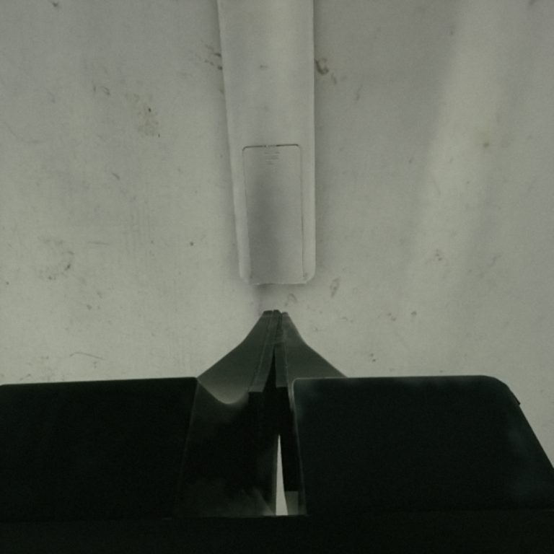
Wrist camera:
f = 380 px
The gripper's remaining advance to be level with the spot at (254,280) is 1 inch.
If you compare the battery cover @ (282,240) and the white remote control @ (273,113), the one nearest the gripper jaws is the battery cover.
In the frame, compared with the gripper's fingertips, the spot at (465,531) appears lower.
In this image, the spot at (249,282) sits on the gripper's left.
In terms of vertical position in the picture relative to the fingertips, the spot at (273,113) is further up.
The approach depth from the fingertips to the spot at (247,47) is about 3 inches.
